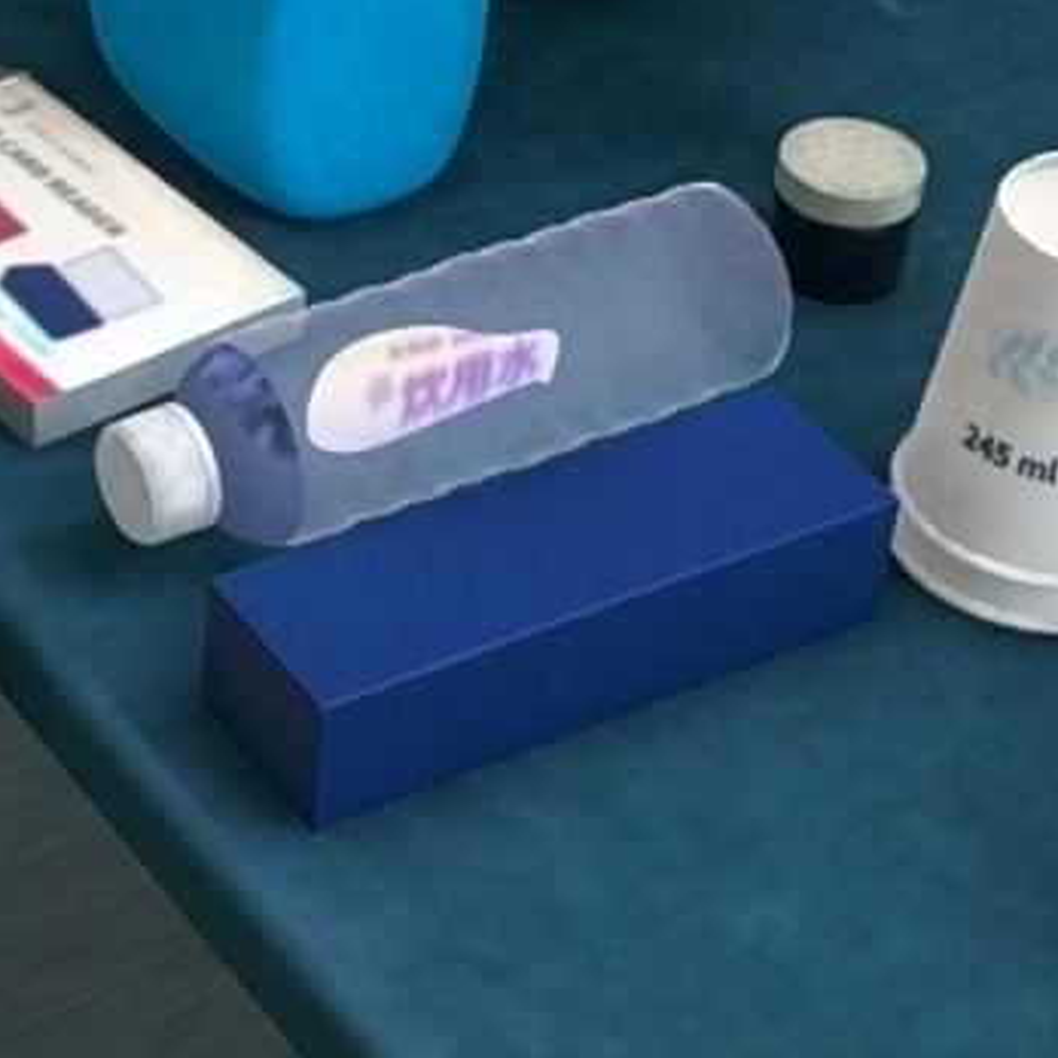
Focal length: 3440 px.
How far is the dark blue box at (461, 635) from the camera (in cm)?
82.6
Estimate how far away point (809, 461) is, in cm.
82.9
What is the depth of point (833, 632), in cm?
83.7
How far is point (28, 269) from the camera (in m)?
0.921
